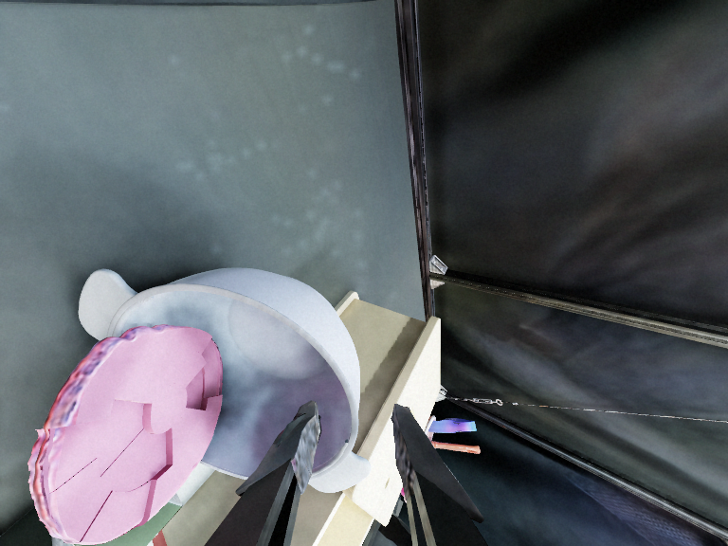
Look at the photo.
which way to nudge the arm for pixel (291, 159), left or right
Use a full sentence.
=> To bring the tool in line with pixel (291, 159), nudge it left.
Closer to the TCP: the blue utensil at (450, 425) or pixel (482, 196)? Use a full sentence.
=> Looking at the blue utensil at (450, 425) and pixel (482, 196), the one closer to the robot's fingers is the blue utensil at (450, 425).
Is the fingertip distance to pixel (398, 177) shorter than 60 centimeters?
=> yes
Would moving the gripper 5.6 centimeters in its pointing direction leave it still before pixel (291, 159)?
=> yes
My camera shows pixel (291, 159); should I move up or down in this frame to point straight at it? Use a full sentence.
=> In the wrist camera frame, the gripper points at pixel (291, 159) by going up.
